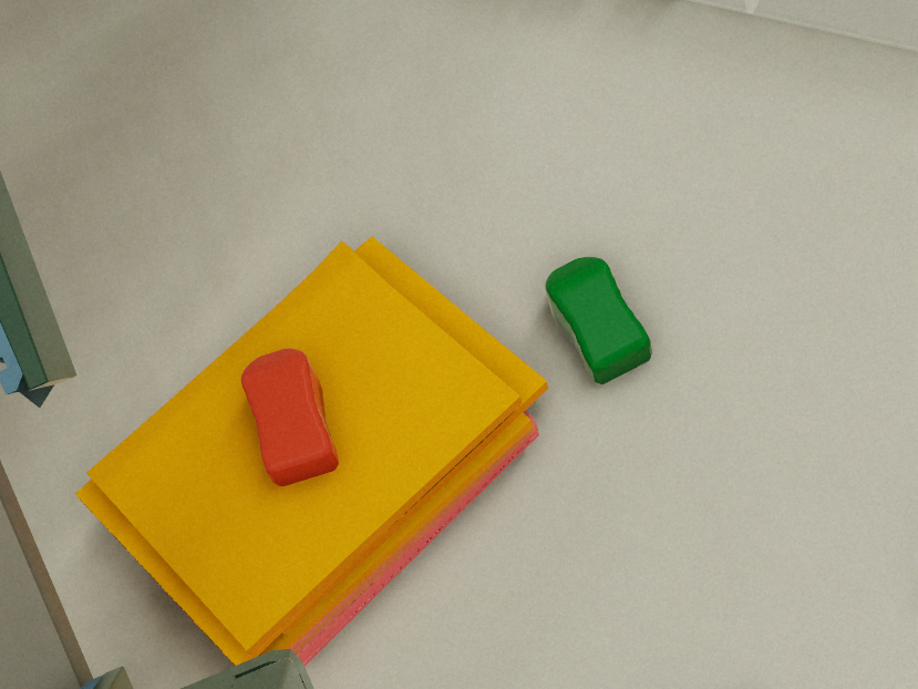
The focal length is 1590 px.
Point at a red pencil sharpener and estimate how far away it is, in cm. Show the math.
Pixel: (286, 460)
Endpoints: (272, 352), (307, 479)
Apparent size = √((307 − 272)² + (479 − 352)²) = 132 px
Real size ≈ 3.7 cm
Distance from the camera = focal length × real size / apparent size = 1590 × 3.7 / 132 = 44.6 cm
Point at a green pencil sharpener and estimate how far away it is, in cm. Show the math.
Pixel: (574, 287)
Endpoints: (565, 264), (626, 372)
Apparent size = √((626 − 565)² + (372 − 264)²) = 124 px
Real size ≈ 3.7 cm
Distance from the camera = focal length × real size / apparent size = 1590 × 3.7 / 124 = 47.4 cm
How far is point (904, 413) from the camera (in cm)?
44.0
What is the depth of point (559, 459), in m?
0.458
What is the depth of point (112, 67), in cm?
57.5
